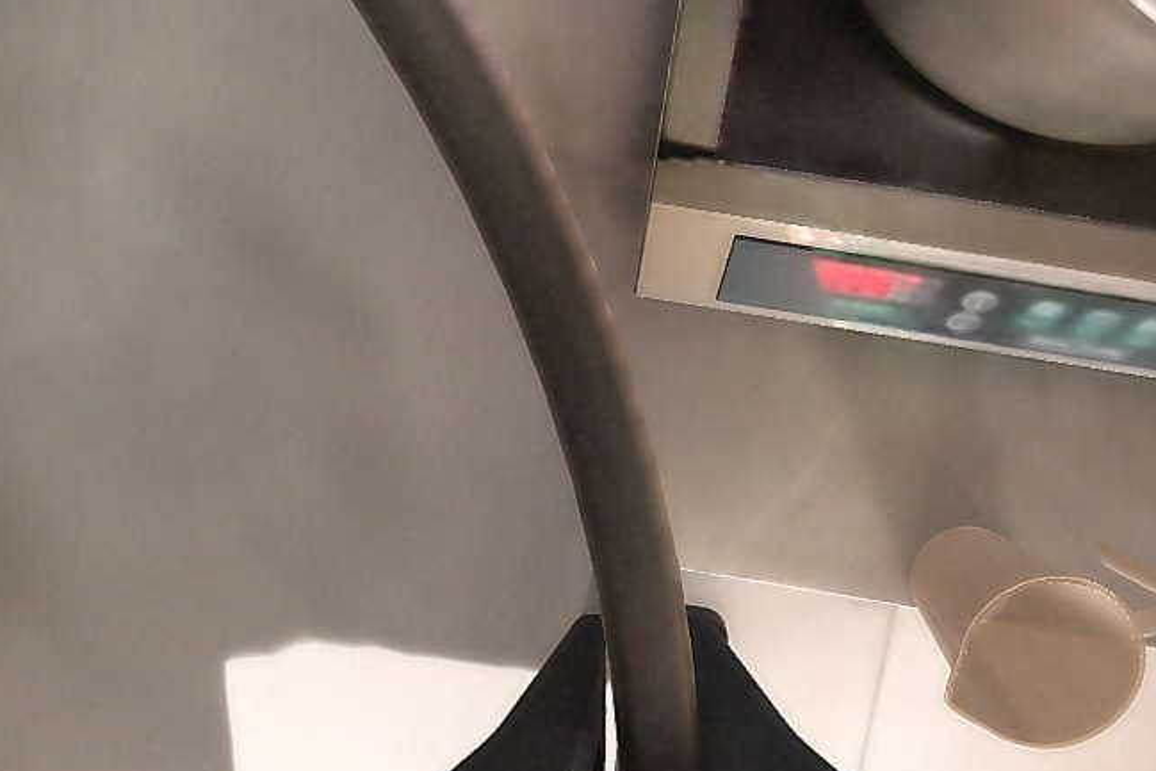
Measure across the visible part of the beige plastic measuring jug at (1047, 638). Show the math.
Real span ≈ 13.8 cm
Opposite edges: (910, 570), (1140, 685)
Span in pixels = √((1140 - 910)² + (685 - 570)²) = 257 px
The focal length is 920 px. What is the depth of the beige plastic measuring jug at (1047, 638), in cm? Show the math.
Distance from the camera = focal length · real span / span in pixels = 920 · 13.8 / 257 = 49.4 cm
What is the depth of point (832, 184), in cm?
42.4
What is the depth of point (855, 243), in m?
0.432
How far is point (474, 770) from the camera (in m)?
0.072
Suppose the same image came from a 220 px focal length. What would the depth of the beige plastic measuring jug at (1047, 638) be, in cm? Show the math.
Distance from the camera = focal length · real span / span in pixels = 220 · 13.8 / 257 = 11.8 cm
